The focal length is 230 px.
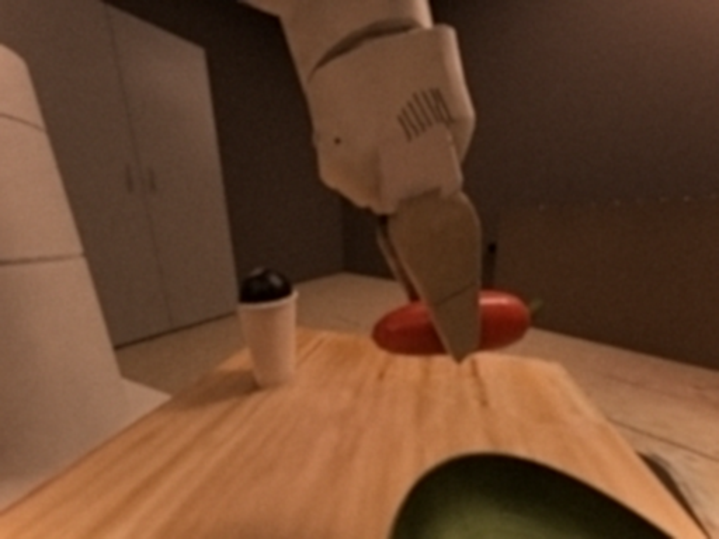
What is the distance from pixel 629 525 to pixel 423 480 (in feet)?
0.423

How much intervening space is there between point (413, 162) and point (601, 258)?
1.705m

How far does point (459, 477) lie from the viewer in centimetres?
18.3

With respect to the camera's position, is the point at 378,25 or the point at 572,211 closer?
the point at 378,25

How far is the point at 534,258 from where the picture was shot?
1.442 metres

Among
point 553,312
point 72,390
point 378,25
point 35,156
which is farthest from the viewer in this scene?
point 553,312

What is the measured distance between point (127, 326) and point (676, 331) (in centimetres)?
296.3

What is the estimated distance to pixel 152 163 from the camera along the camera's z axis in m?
1.405

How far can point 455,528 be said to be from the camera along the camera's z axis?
0.169 metres

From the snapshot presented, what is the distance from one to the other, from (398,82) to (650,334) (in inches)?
72.79

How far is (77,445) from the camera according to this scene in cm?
40.0

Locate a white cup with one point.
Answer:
(273,362)

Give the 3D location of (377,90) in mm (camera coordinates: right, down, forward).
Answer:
(8, -85, 109)

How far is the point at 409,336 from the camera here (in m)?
0.155

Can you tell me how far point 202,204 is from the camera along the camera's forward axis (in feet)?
5.324

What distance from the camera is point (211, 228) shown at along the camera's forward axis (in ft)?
5.502

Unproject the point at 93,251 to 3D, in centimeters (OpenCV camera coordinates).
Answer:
(-147.1, -9.7, 126.4)
